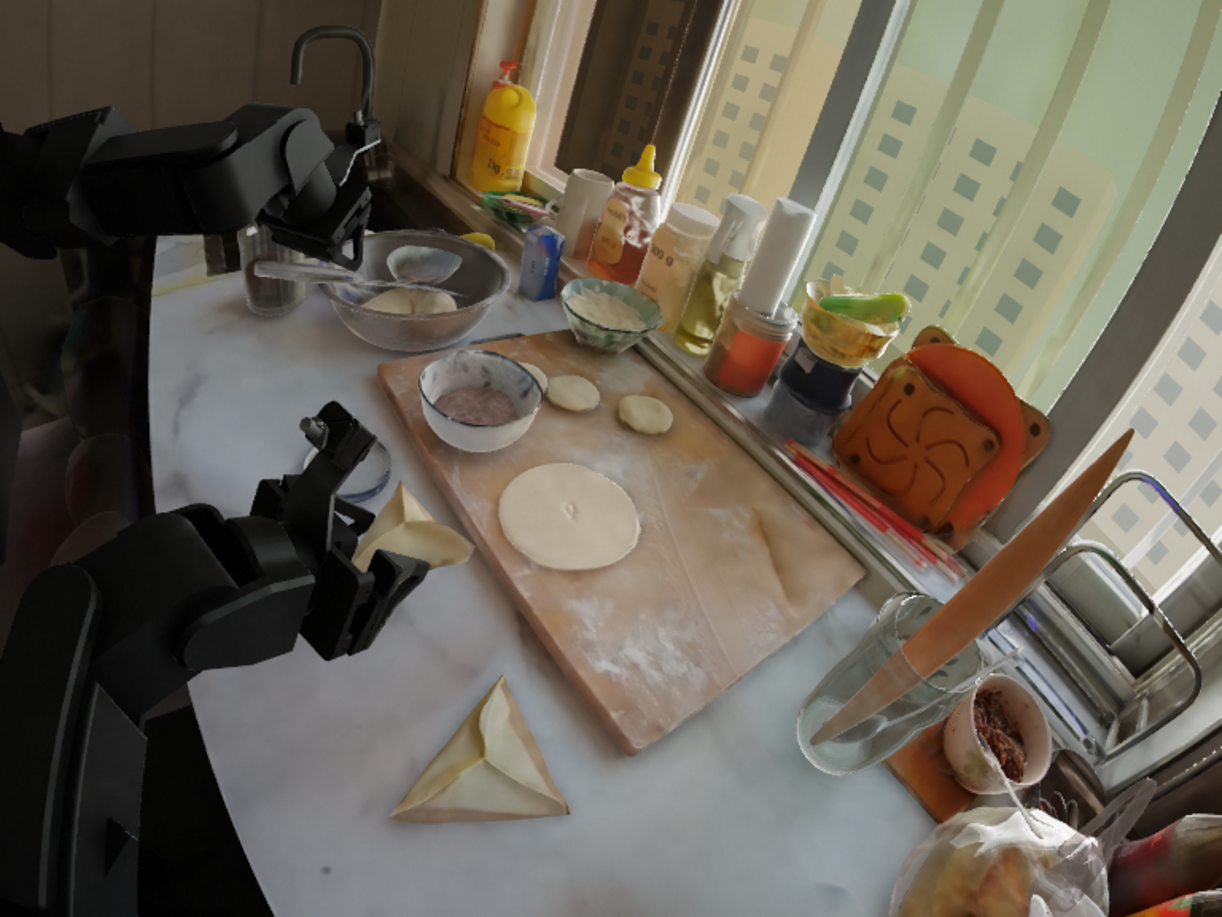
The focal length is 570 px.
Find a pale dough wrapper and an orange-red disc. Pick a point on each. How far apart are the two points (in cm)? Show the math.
Pale dough wrapper: at (562, 516), depth: about 49.1 cm
Orange-red disc: at (965, 379), depth: about 52.2 cm
Difference in the image plane: about 43.7 cm
Depth difference = 52.2 - 49.1 = 3.1 cm
Distance = sqrt(difference in the image plane^2 + depth difference^2) = sqrt(43.7^2 + 3.1^2) = 43.8 cm
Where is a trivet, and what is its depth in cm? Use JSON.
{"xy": [931, 432], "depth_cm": 54.3}
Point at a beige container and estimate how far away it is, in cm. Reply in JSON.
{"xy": [678, 269], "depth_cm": 69.8}
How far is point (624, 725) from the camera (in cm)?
36.7
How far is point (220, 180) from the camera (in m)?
0.29
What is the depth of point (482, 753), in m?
0.33
